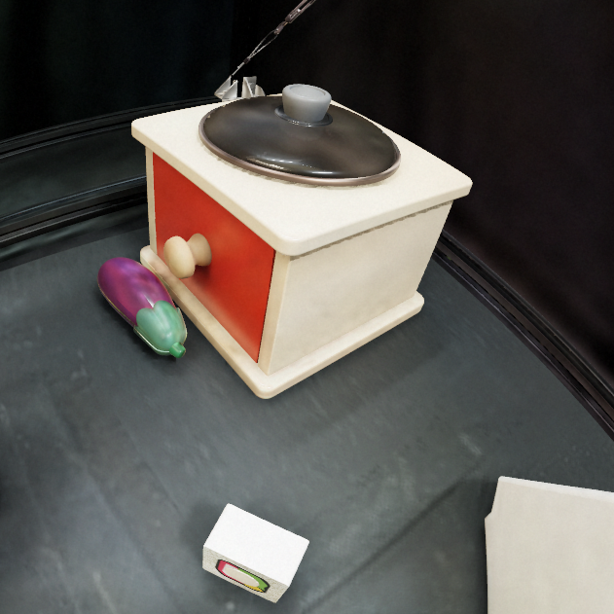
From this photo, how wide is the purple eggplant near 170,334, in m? 0.030 metres
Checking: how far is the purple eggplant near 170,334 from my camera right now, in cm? 26.2 centimetres
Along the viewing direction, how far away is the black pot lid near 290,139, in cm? 21.9 centimetres
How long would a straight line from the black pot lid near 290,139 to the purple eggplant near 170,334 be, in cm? 12.3 centimetres
